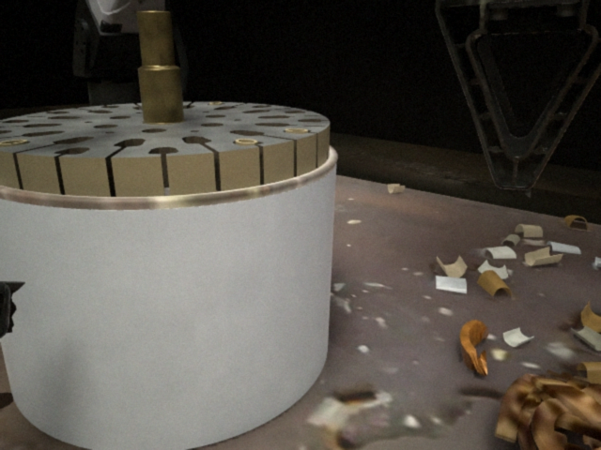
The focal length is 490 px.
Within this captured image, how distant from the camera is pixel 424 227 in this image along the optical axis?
36.5 centimetres

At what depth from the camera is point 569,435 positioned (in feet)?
0.560

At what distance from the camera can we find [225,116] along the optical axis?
197 millimetres

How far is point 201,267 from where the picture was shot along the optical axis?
14.0 centimetres

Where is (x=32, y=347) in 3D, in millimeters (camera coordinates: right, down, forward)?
(-83, 38, 152)

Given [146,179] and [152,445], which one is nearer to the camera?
[146,179]

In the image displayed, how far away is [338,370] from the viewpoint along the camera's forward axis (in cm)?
20.2

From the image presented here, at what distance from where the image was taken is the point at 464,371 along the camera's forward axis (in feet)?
0.666

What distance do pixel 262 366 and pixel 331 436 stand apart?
0.035m

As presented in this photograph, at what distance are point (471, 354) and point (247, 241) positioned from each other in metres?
0.110

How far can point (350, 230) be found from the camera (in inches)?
14.00

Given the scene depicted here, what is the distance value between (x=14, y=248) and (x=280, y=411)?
10.2 cm

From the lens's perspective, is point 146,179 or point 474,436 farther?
point 474,436

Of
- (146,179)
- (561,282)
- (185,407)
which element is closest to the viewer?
(146,179)

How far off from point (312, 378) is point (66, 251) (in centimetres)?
10.2

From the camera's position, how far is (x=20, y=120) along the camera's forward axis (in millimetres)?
189

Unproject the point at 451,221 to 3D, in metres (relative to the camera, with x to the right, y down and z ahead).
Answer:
(0.115, -0.003, 0.378)

